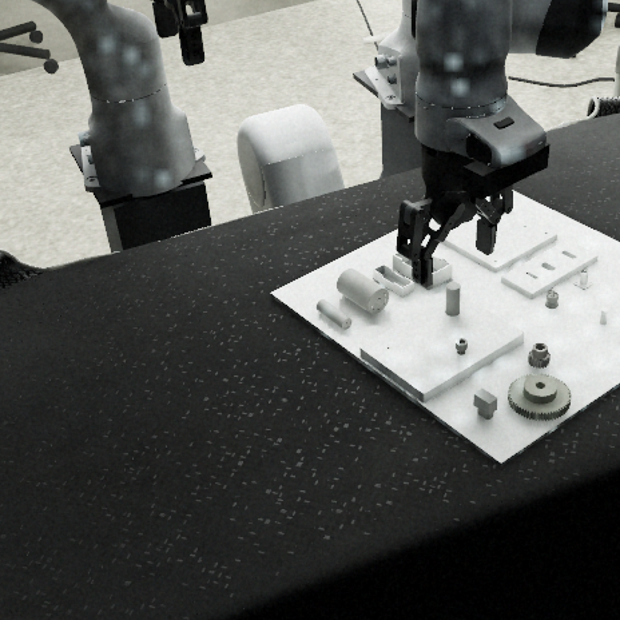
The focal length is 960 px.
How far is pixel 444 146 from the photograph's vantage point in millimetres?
927

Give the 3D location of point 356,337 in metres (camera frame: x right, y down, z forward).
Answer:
(0.052, 0.032, 1.086)

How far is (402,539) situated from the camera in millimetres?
854

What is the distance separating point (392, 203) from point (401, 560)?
60.5 centimetres

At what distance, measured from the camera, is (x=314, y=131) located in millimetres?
1514

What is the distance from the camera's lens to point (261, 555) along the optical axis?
85.3cm

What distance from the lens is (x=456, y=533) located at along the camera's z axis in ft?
2.826

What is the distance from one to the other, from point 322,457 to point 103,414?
24.9 cm

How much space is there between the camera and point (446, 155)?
939 millimetres

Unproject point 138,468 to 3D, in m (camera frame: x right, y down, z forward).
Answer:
(-0.173, 0.160, 0.954)

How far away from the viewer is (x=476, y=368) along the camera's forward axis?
1.020 metres

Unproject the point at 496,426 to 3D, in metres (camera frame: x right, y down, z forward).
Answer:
(0.187, 0.118, 0.954)

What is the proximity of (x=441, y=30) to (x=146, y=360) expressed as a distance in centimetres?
48.8

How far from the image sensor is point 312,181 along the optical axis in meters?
1.492

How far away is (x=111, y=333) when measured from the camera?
1138mm
